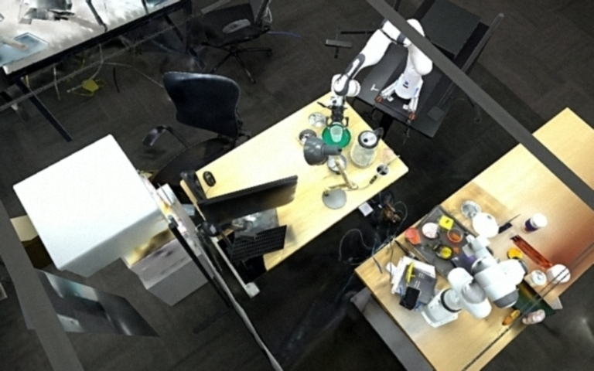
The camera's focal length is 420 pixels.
the clear electric kettle at (363, 154) depth beyond point (290, 186) (feet):
1.3
deeper of the black computer monitor at (264, 205) and the office chair at (243, 15):
office chair
which farther the large white box at (117, 218) vs the grey box at (155, 263):
grey box
point (295, 114) depth (from camera) (feet):
9.1
deeper of point (459, 64) and the keyboard at (276, 236):
point (459, 64)
farther one between point (444, 175) and point (552, 247):
point (444, 175)
estimated depth of point (58, 14) (feet):
9.1
distance camera to point (537, 247) (feet):
8.3
